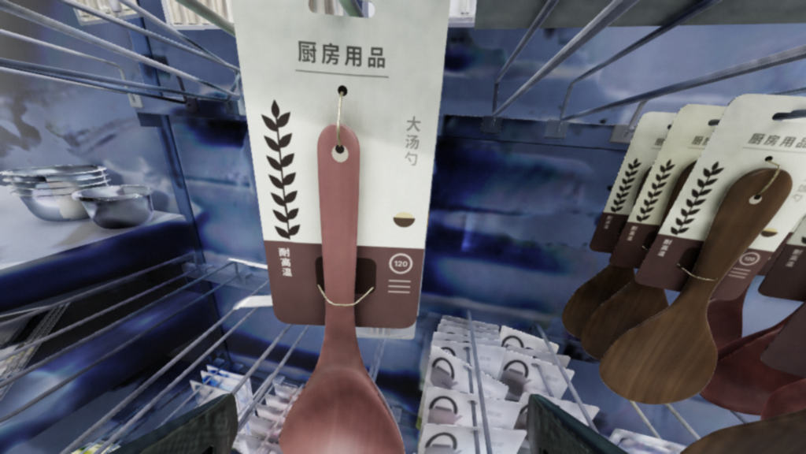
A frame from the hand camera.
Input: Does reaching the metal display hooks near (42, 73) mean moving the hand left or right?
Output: Left.
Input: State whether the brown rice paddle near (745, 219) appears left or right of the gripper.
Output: Right.
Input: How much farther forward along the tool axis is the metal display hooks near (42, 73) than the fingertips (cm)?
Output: 19.6 cm.
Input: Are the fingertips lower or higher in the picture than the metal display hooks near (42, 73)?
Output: Lower.
